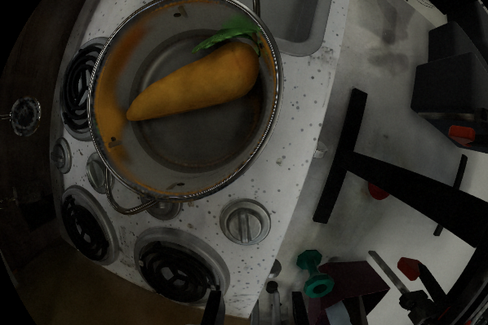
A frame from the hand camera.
Query: how much to nudge the hand left or right for the carrot plush toy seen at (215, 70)
In centimetres, please. Return JSON. Positive means right.
Result: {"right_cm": -2.4}
Query: how much to nudge the hand left or right for the hob knob seen at (246, 223)
In centimetres, please. Return JSON. Positive means right.
Result: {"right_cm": -1.1}
Query: how much to nudge the hand left or right for point (109, 304)
In centimetres, please. Return JSON. Positive means right.
Result: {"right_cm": -21.4}
